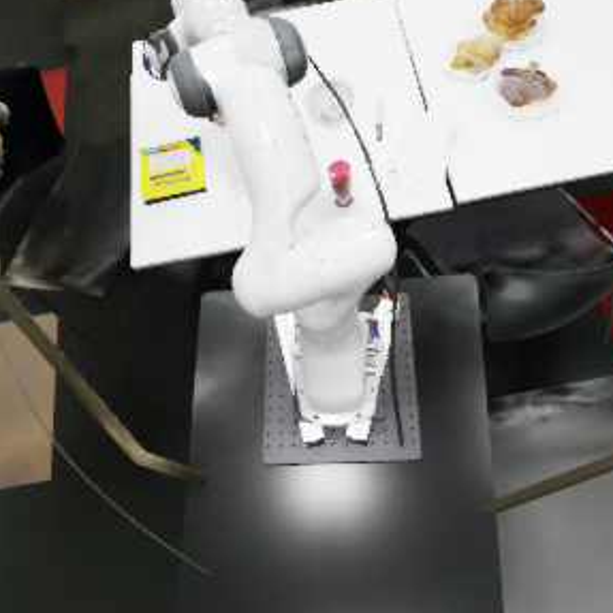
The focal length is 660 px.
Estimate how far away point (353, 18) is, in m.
1.81
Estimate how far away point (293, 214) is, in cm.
93.5
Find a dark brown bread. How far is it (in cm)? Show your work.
Position in the image: (517, 82)
Endpoints: (498, 92), (548, 77)
Apparent size = √((548 - 498)² + (92 - 77)²) = 52 px
Real size ≈ 11.9 cm
Depth = focal length · real size / apparent size = 660 · 11.9 / 52 = 151.0 cm
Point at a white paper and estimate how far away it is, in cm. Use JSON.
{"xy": [423, 137], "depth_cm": 158.5}
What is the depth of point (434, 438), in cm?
124.8
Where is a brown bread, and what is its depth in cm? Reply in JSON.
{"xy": [513, 9], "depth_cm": 162.7}
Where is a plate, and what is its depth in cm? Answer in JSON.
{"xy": [517, 112], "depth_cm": 157.4}
